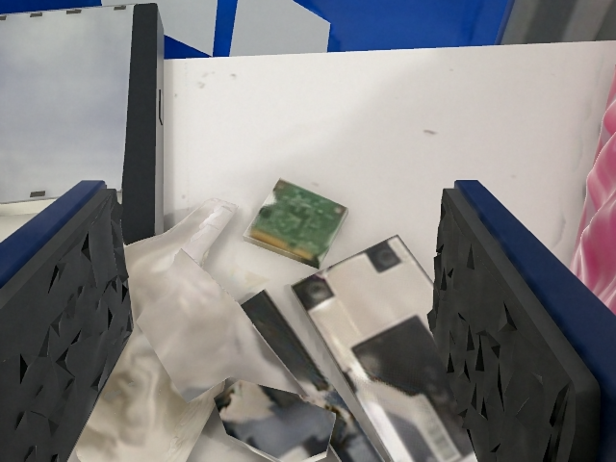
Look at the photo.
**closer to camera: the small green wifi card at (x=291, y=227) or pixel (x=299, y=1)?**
small green wifi card at (x=291, y=227)

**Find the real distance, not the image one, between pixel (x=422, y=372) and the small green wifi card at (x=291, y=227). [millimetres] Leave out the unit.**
65

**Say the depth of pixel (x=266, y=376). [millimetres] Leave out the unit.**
142

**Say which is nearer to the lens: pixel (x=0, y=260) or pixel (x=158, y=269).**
pixel (x=0, y=260)

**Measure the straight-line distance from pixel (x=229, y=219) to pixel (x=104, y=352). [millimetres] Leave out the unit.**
128

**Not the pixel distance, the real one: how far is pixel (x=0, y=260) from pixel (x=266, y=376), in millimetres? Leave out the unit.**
85

